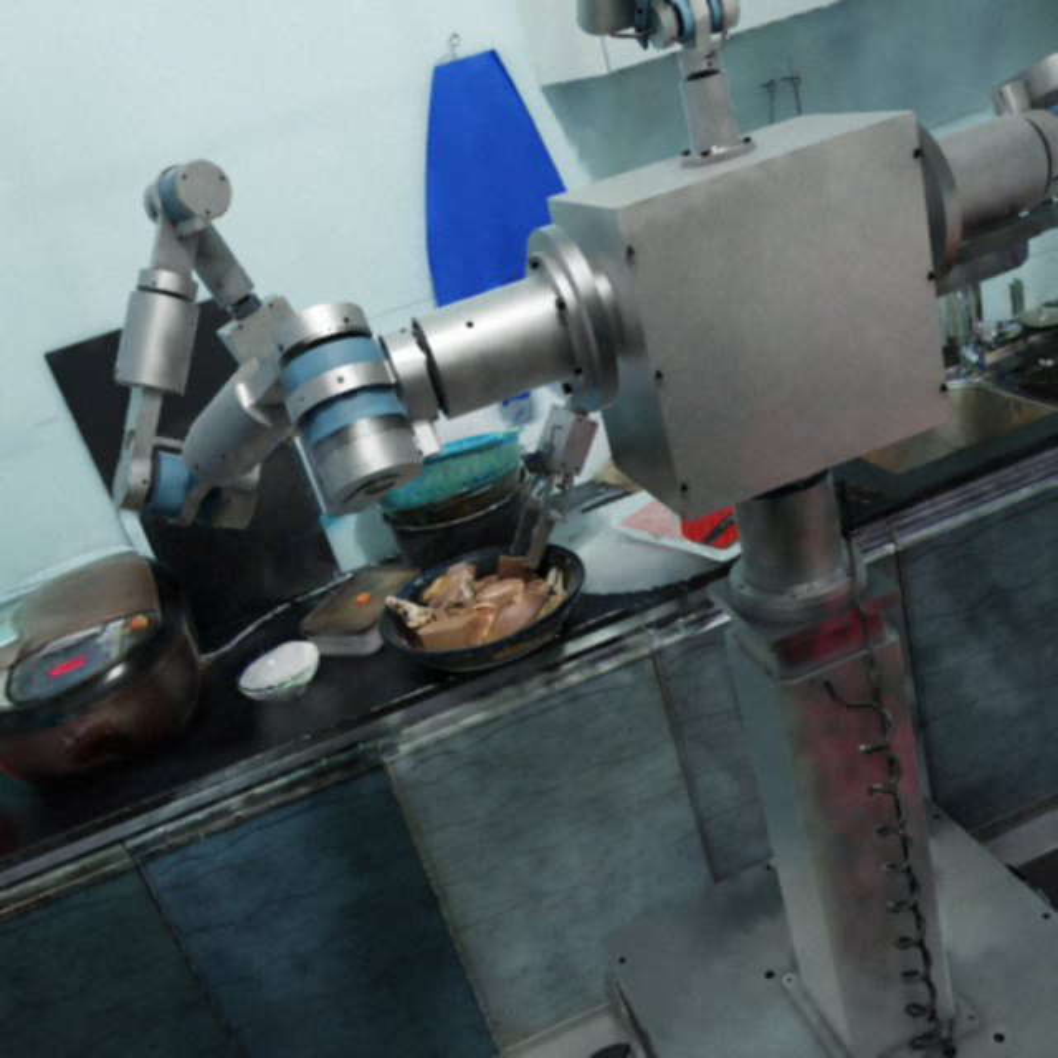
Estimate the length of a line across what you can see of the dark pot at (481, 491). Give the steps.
Real span ≈ 20.6 cm
Opposite edges: (395, 519), (520, 470)
Span in pixels = √((520 - 395)² + (519 - 470)²) = 134 px
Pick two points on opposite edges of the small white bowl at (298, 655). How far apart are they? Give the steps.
Real span ≈ 11.7 cm
Opposite edges: (238, 686), (315, 647)
Span in pixels = √((315 - 238)² + (686 - 647)²) = 86 px
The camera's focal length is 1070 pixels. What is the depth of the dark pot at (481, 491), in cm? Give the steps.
Depth = focal length × real span / span in pixels = 1070 × 20.6 / 134 = 164.5 cm
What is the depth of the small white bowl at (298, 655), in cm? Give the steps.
Depth = focal length × real span / span in pixels = 1070 × 11.7 / 86 = 145.6 cm
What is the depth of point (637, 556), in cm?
158.6
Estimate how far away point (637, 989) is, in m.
1.475
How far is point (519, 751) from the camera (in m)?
1.496
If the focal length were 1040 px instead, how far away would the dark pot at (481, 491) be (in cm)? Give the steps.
Depth = focal length × real span / span in pixels = 1040 × 20.6 / 134 = 159.9 cm
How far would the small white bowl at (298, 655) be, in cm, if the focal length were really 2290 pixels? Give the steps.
Depth = focal length × real span / span in pixels = 2290 × 11.7 / 86 = 311.5 cm
